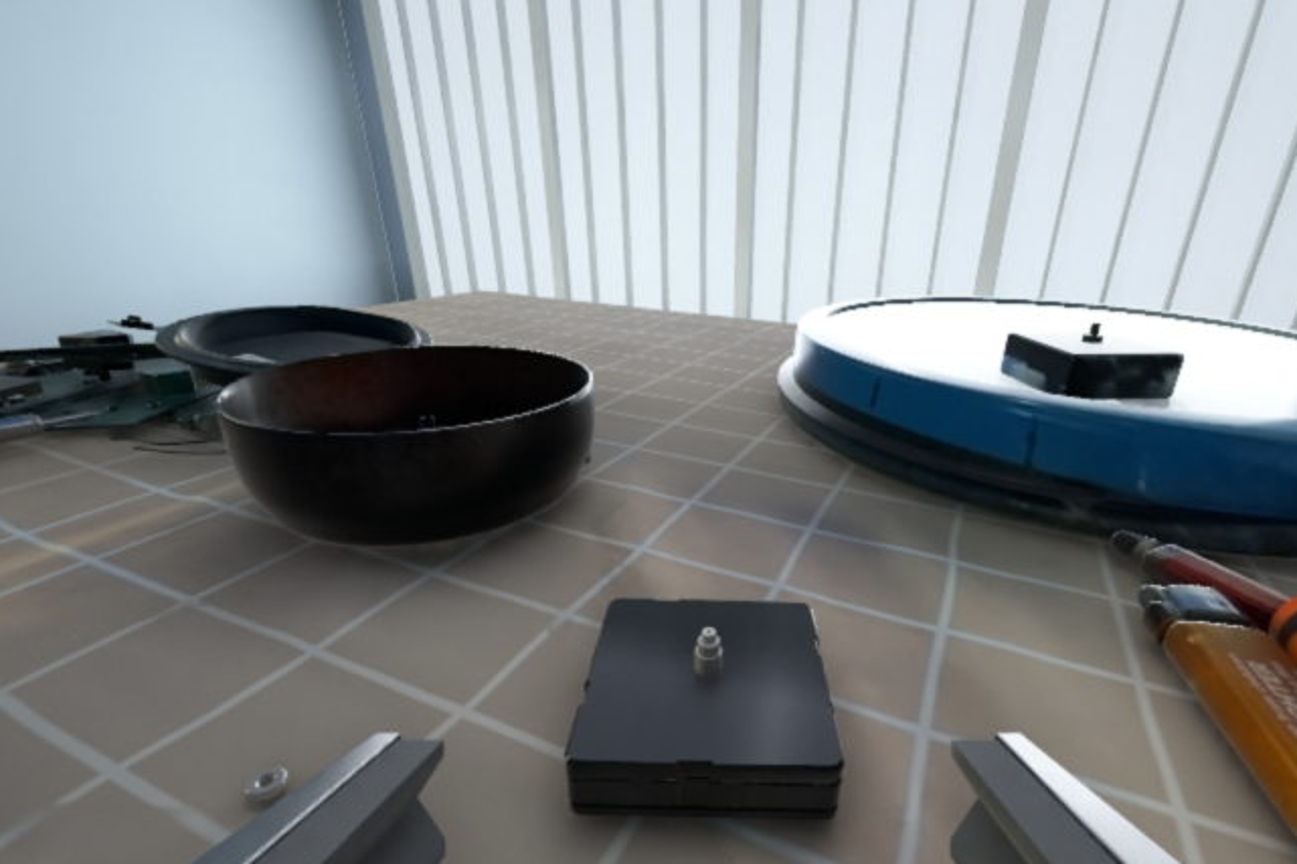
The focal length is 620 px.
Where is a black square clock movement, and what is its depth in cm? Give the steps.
Position in the image: (699, 680)
Endpoints: (579, 706), (833, 711)
Span in pixels = √((833 - 579)² + (711 - 706)²) = 254 px
True span ≈ 5.5 cm
Depth = focal length · true span / span in pixels = 620 · 5.5 / 254 = 13.4 cm
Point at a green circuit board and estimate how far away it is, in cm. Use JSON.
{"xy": [162, 401], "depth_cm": 34.9}
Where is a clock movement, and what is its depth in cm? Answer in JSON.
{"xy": [1144, 375], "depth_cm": 25.5}
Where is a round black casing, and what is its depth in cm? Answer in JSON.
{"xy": [389, 478], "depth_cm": 19.6}
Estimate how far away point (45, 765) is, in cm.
13.5
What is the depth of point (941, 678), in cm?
16.9
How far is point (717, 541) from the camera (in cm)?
23.3
